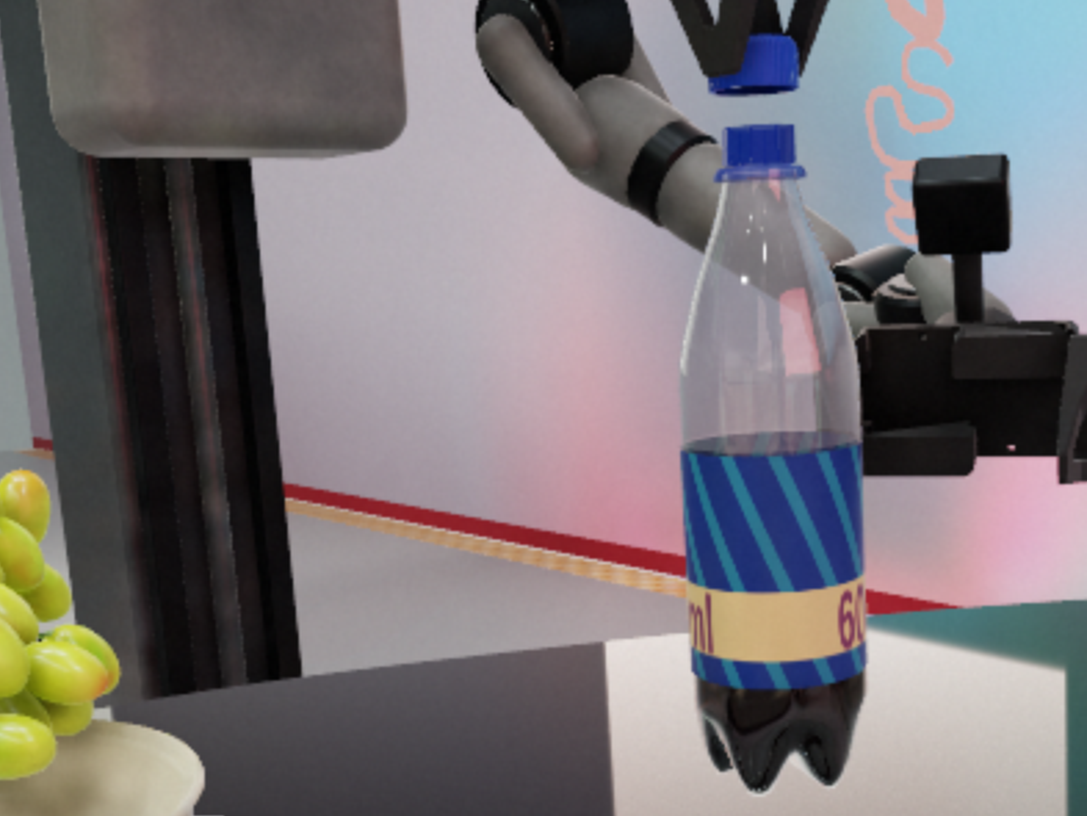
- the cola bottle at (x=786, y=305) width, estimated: 6.2 centimetres
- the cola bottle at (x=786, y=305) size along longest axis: 22.0 centimetres
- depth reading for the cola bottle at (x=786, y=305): 46.9 centimetres
